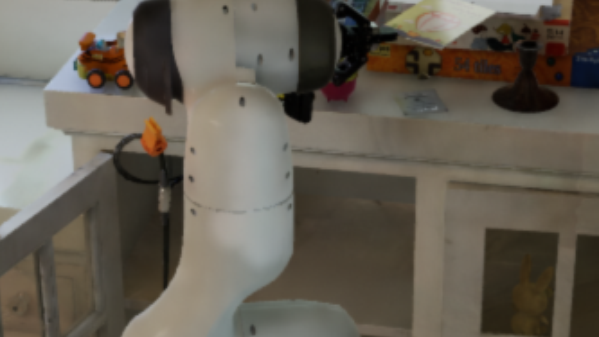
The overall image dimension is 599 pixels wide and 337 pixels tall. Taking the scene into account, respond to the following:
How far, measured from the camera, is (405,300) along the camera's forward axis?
2.567 meters

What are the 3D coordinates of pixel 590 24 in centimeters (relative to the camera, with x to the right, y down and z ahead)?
(44.2, -21.9, 243.3)

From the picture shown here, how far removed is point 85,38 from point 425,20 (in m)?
0.520

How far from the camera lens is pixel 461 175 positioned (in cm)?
232.3

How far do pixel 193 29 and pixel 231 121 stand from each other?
11.0 centimetres

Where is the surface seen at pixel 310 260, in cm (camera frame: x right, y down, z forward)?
(1.8, 15.3, 267.7)

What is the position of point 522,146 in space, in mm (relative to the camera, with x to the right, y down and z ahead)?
(313, -31, 2252)

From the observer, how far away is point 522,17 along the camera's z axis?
7.581ft

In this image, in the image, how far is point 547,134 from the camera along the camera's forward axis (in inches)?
88.01

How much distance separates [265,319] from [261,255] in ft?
0.328

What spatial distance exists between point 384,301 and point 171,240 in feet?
1.326

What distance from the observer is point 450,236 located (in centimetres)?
234.6

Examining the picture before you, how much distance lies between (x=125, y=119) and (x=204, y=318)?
81.4 cm

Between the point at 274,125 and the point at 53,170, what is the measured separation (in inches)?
44.17

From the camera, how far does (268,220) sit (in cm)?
156.1

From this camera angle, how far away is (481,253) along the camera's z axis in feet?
7.711

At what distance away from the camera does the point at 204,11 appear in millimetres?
1574

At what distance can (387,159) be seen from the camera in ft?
7.623
